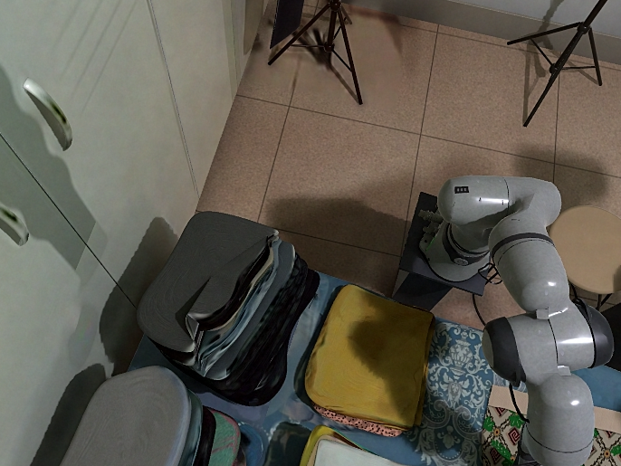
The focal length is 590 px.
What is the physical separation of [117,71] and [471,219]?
754 mm

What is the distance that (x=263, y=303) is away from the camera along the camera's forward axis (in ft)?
4.269

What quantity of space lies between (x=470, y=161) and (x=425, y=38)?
1.909ft

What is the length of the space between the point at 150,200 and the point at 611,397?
1238 millimetres

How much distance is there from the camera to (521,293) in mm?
1036

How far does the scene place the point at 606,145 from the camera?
7.464ft

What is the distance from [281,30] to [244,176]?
0.523 meters

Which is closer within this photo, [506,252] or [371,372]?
[506,252]

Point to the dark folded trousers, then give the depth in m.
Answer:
(237,349), 1.229 m

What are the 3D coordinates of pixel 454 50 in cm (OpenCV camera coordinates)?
(58.6, -74.2, 240.3)

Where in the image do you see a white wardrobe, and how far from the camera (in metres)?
[194, 80], 1.592 metres

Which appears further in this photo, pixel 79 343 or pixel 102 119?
pixel 79 343

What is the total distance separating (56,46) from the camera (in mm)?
852

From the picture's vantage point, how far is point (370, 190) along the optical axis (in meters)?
2.135

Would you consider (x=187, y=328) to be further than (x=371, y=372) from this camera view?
No

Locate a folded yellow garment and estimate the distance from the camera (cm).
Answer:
[359, 362], 142.4 cm

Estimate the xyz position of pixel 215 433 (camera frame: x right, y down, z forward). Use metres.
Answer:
(-0.194, 0.413, 1.218)

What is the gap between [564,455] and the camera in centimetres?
102.0

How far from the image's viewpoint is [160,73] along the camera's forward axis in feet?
4.322

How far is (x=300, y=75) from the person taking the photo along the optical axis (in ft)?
7.565

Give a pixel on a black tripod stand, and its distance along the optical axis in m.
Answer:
(338, 10), 2.036 m
